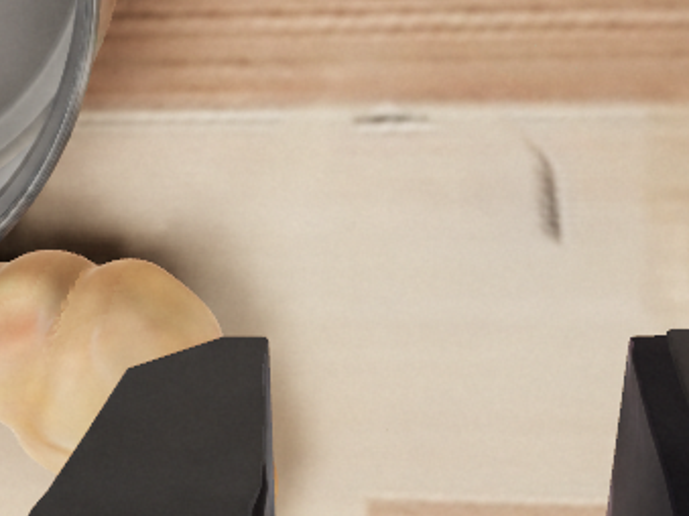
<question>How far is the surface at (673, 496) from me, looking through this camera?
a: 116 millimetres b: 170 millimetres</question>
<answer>a: 116 millimetres</answer>
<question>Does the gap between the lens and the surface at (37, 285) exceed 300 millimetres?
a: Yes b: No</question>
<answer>b: No</answer>
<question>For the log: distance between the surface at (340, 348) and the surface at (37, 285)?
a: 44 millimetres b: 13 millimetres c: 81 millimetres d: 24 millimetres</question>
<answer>a: 44 millimetres</answer>
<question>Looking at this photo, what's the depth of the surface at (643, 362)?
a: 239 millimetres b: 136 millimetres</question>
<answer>b: 136 millimetres</answer>
